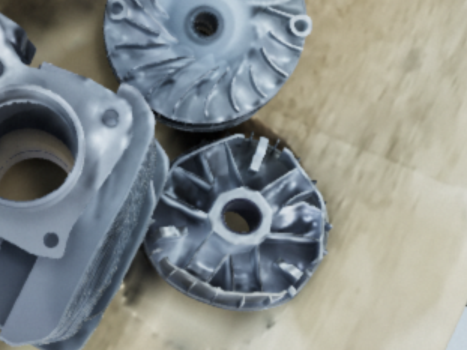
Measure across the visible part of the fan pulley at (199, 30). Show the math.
Physical size ≈ 12.7 cm
Edges: (103, 30), (310, 30)
Apparent size = 310 - 103 = 207 px
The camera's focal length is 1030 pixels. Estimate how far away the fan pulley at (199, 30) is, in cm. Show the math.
Depth = focal length · physical size / apparent size = 1030 · 12.7 / 207 = 63.2 cm
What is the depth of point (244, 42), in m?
0.638
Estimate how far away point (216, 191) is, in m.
0.667
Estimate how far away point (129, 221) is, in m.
0.554
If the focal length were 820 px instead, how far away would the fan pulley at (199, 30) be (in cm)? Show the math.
Depth = focal length · physical size / apparent size = 820 · 12.7 / 207 = 50.3 cm
